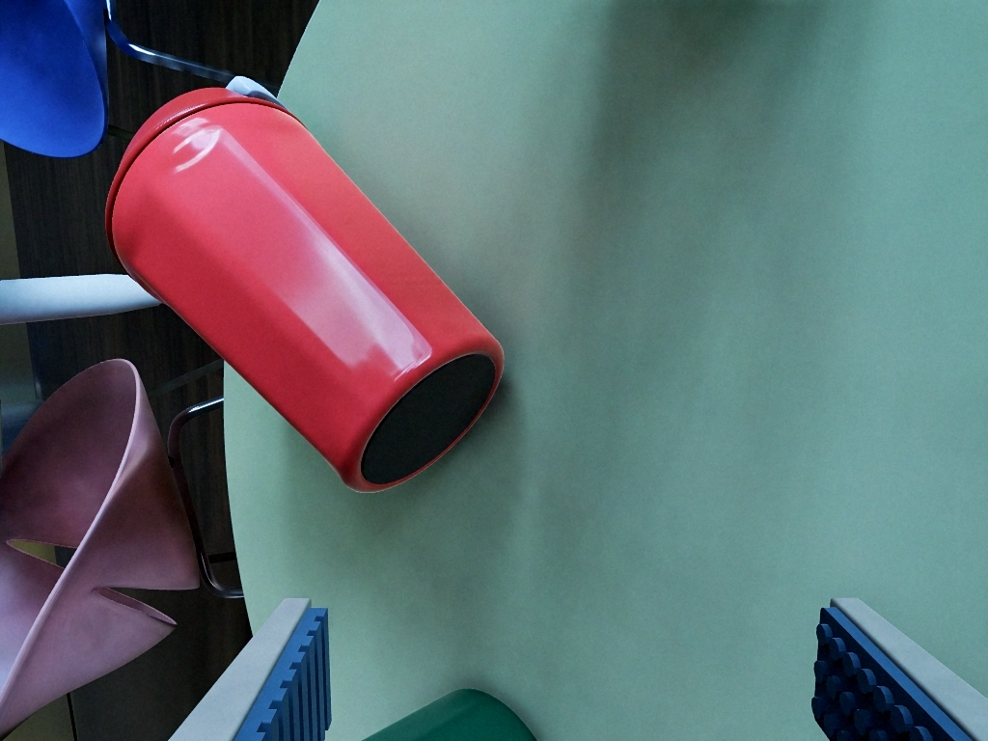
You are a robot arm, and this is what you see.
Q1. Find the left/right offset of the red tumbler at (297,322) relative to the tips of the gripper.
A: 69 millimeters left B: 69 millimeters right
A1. A

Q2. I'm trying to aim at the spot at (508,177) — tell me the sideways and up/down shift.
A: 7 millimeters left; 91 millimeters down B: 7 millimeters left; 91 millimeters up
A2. B

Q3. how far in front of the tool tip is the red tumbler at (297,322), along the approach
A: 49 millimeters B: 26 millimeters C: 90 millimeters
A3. C

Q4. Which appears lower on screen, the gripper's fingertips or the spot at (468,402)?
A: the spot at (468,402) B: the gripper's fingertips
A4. B

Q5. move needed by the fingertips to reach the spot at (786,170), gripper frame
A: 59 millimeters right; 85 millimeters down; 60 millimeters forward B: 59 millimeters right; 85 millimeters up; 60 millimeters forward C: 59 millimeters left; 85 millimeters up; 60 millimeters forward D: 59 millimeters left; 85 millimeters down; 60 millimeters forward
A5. B

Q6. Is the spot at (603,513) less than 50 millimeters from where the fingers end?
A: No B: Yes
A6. A

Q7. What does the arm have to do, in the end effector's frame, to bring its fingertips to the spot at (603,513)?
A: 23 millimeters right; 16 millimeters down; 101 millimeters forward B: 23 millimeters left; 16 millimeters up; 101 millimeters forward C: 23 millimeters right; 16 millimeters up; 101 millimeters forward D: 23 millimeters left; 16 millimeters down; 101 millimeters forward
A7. A

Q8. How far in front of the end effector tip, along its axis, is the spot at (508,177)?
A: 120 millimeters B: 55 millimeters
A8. A

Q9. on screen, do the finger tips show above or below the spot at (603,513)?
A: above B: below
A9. B

